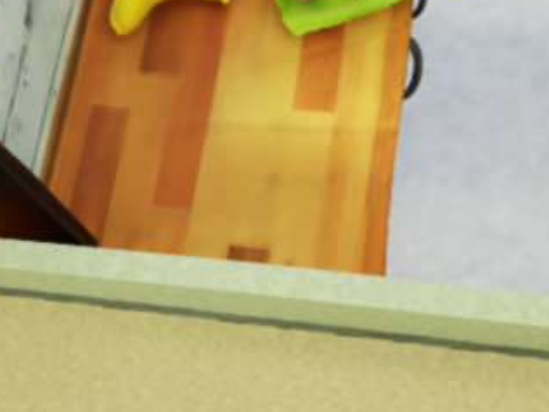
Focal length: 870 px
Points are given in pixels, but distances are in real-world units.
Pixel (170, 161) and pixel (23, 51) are 12.3cm apart.
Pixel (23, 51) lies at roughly 58.5cm from the camera.
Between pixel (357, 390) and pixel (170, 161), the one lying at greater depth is pixel (170, 161).
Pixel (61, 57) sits 65.0cm from the camera.
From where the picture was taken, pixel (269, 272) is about 39.1cm away.
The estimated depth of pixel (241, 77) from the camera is 64.1cm.
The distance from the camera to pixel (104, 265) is 40.3cm.
